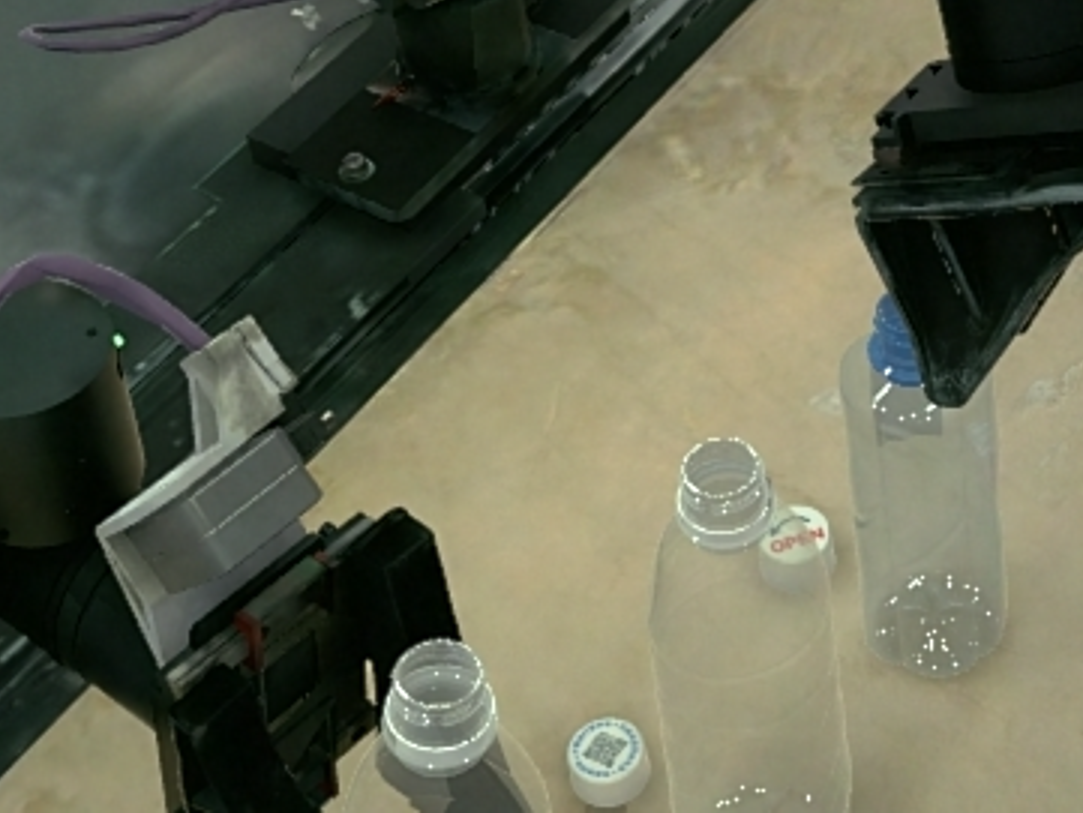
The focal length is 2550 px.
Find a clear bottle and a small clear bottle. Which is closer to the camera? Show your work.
Clear bottle: at (712, 631), depth: about 80.6 cm
Small clear bottle: at (922, 571), depth: about 93.5 cm
Depths: 80.6 < 93.5
Closer to the camera: clear bottle
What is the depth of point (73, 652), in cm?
77.1
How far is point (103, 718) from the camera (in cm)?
99.8
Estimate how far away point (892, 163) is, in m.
0.76
